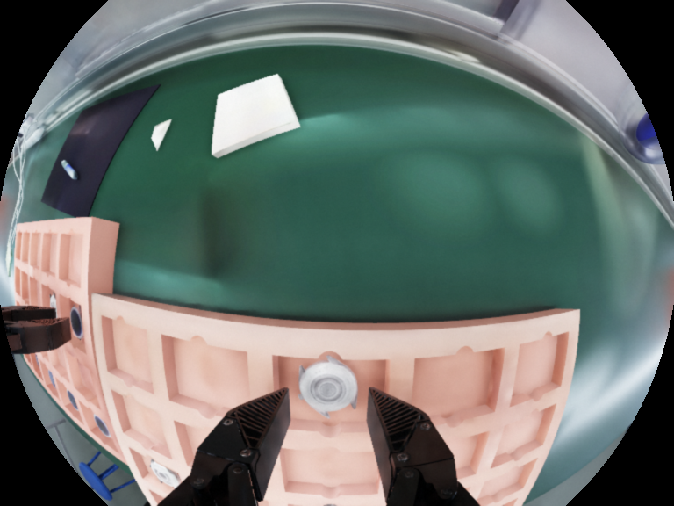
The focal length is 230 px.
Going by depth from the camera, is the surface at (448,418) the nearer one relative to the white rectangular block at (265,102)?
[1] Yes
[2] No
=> [1]
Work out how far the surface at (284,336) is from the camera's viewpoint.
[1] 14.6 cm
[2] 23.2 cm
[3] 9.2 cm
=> [1]
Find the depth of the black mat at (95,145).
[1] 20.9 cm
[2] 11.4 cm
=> [1]
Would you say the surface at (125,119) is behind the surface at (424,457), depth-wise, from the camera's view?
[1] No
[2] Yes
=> [2]
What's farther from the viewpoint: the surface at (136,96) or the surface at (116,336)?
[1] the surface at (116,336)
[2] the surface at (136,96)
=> [2]
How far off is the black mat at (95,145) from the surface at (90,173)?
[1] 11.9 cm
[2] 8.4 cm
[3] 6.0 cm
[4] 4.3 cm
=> [3]
